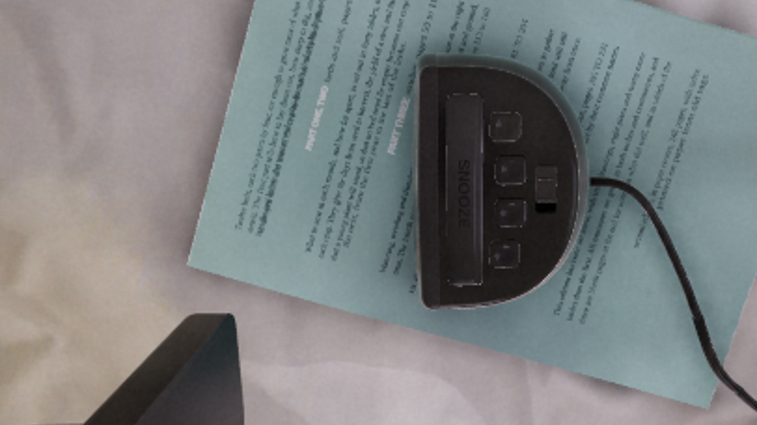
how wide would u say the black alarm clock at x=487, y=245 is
6.6 centimeters, roughly.
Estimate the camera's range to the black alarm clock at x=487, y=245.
The black alarm clock at x=487, y=245 sits about 25.8 centimeters away.
